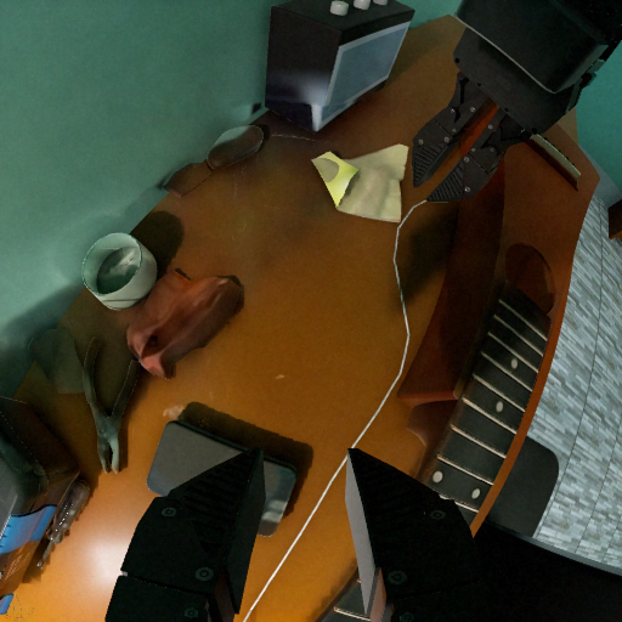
Operator: i need the depth for the small white cup at pixel x=117, y=266
Robot: 10 inches
Operator: Depth to the black box at pixel x=337, y=57, please.
Robot: 9 inches
Operator: I'm wondering how far the flat grey-green scrap at pixel x=57, y=369 is from the reddish-brown cloth at pixel x=191, y=305.
Robot: 6 inches
